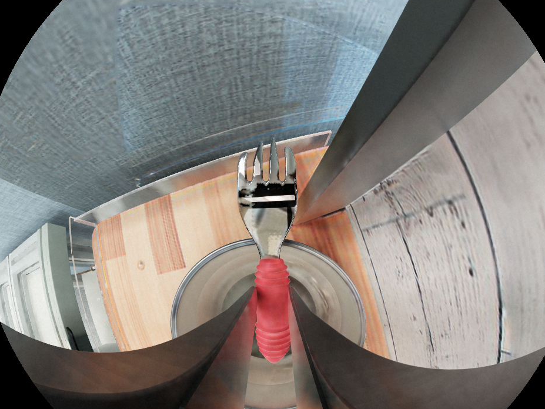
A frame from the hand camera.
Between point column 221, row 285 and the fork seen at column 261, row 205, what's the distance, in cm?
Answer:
approximately 9.2cm
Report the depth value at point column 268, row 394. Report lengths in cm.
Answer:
approximately 10.3cm
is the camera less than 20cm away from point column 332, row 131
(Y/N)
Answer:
N
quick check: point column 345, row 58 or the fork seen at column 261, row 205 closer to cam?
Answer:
the fork seen at column 261, row 205
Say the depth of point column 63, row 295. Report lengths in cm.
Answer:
approximately 16.0cm
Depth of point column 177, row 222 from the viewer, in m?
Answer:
approximately 0.166m
